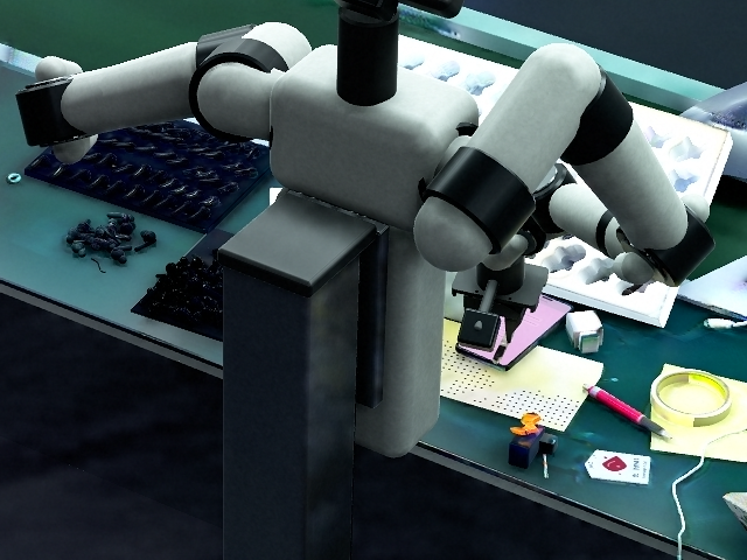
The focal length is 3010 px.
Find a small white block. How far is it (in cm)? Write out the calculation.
Pixel: (586, 331)
Edges: (567, 333), (603, 330)
Span in pixels = √((603 − 567)² + (333 − 330)²) = 36 px
Physical span ≈ 4.4 cm
Distance = focal length × physical span / span in pixels = 3010 × 4.4 / 36 = 367.9 cm
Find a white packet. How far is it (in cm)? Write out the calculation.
Pixel: (606, 460)
Edges: (584, 463), (648, 471)
Span in pixels = √((648 − 584)² + (471 − 463)²) = 64 px
Physical span ≈ 7.3 cm
Distance = focal length × physical span / span in pixels = 3010 × 7.3 / 64 = 343.3 cm
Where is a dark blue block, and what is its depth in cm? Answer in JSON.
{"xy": [535, 438], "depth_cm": 342.7}
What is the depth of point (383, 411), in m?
3.119
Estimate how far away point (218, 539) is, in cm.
446.4
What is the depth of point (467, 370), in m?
3.574
